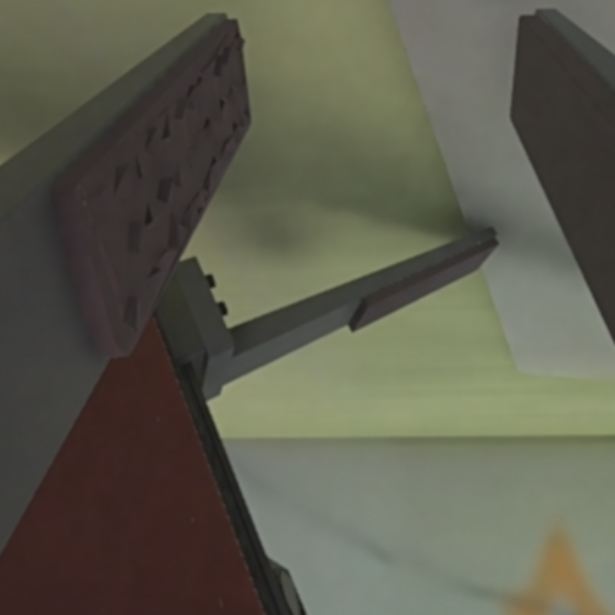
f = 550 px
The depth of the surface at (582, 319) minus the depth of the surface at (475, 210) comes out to five centimetres.
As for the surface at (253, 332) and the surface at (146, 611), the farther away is the surface at (253, 332).
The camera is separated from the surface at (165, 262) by six centimetres.
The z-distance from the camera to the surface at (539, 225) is seventeen centimetres.
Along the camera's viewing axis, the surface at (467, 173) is sixteen centimetres out.
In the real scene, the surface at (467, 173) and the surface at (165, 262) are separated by twelve centimetres, point to point.
